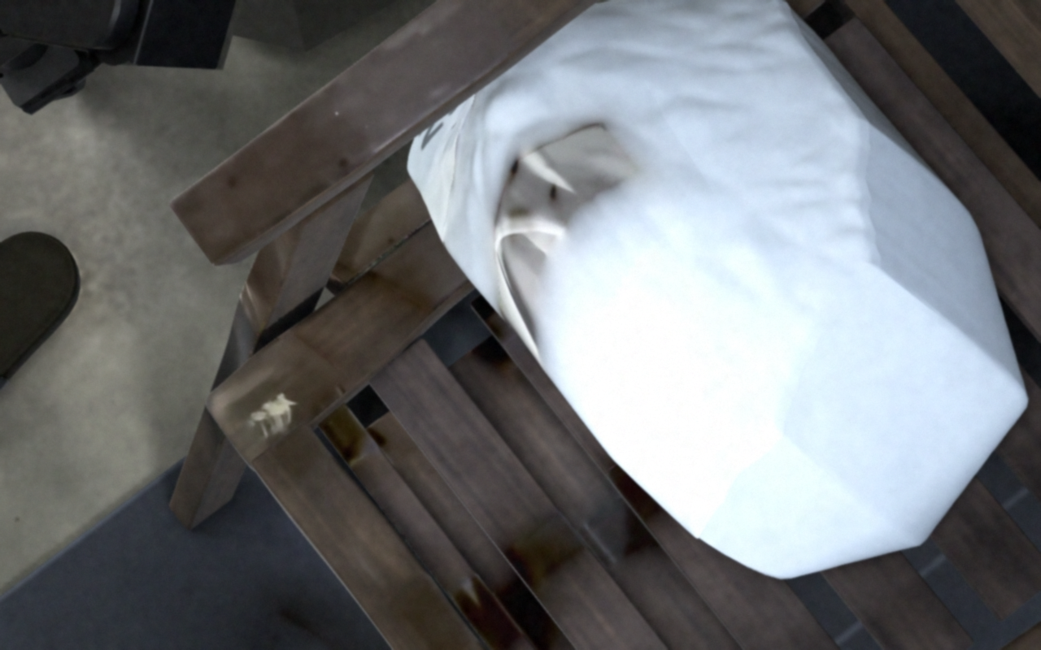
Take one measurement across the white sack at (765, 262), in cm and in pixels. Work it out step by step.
Actual span ≈ 27.8 cm
Edges: (576, 413), (911, 147)
Span in the image = √((911 - 576)² + (413 - 147)²) = 428 px
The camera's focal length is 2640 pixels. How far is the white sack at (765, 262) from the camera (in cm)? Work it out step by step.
Distance from the camera = focal length × actual span / span in the image = 2640 × 27.8 / 428 = 171.5 cm
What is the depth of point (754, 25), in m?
1.69
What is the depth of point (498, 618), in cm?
167.5
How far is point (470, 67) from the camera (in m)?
1.57
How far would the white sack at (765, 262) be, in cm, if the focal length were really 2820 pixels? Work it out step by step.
Distance from the camera = focal length × actual span / span in the image = 2820 × 27.8 / 428 = 183.2 cm
